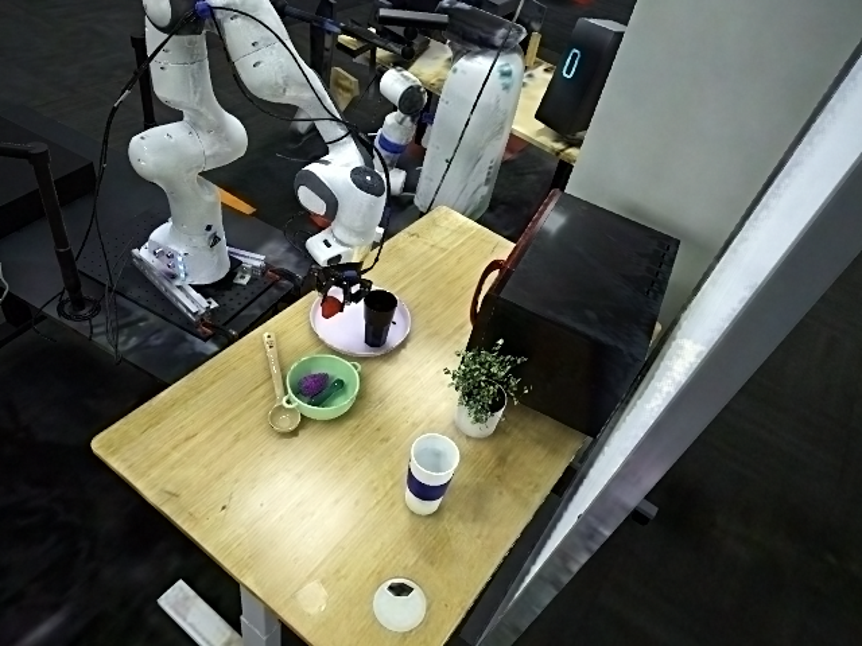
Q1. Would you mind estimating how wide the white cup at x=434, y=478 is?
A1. roughly 0.08 m

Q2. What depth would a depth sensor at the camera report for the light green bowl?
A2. roughly 1.46 m

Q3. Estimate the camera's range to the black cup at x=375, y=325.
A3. roughly 1.49 m

